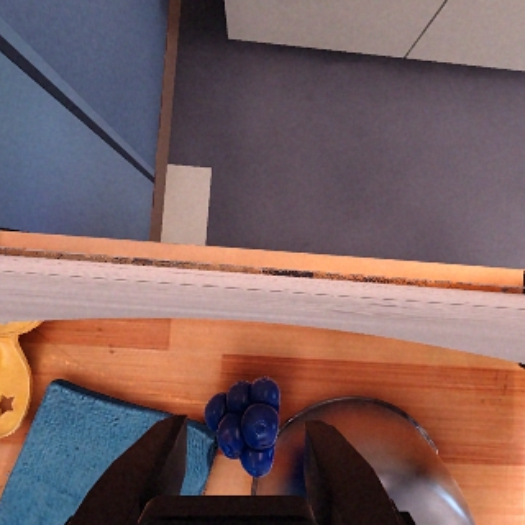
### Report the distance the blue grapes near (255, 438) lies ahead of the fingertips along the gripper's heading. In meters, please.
0.011 meters or so.

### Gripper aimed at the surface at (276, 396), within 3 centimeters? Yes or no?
Yes

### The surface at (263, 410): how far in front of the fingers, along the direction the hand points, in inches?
0.7 inches from the fingertips.

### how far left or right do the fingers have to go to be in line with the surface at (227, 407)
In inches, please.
About 0.4 inches left.

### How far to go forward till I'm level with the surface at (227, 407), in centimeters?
3.0 centimeters in the pointing direction.

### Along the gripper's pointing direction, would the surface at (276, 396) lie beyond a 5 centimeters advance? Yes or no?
No

